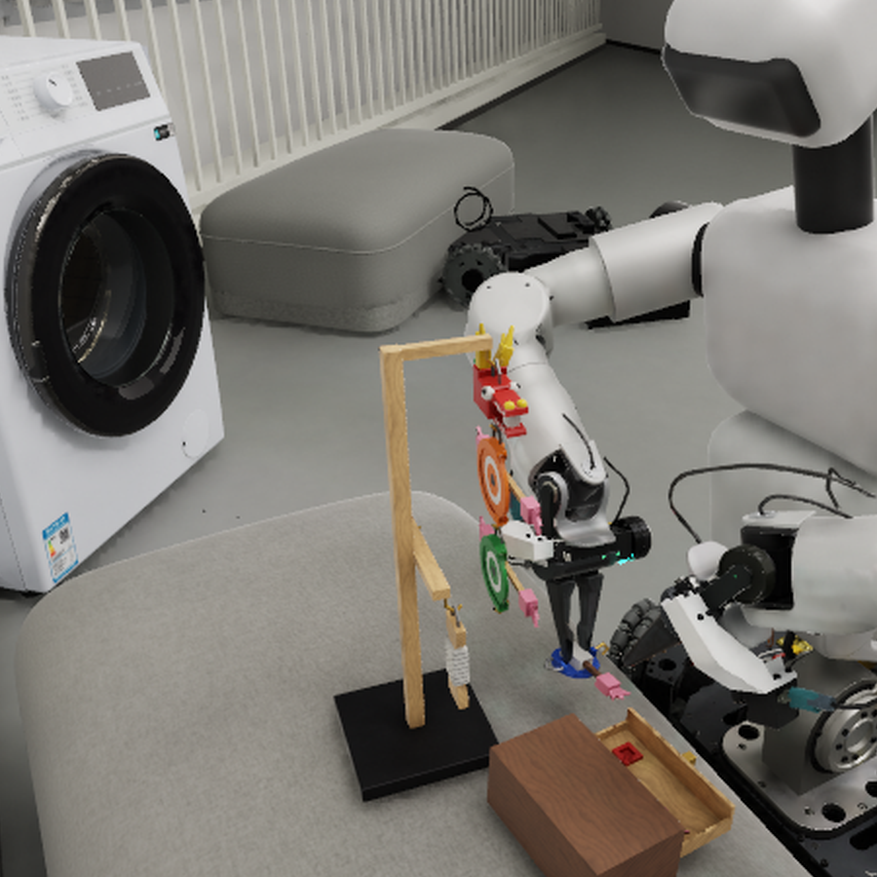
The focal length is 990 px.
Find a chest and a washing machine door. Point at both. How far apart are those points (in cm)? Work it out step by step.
Chest: pixel (632, 794), depth ≈ 77.1 cm
Washing machine door: pixel (129, 234), depth ≈ 167.1 cm
Offset across the image ≈ 100.0 cm
Depth offset = 167.1 − 77.1 = 90.0 cm
Distance = √(offset across the image² + depth offset²) = √(100.0² + 90.0²) = 134.5 cm
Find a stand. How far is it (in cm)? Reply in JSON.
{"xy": [418, 712], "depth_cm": 88.1}
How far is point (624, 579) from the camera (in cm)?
175.0
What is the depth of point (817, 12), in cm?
64.2
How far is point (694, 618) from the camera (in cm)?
67.2
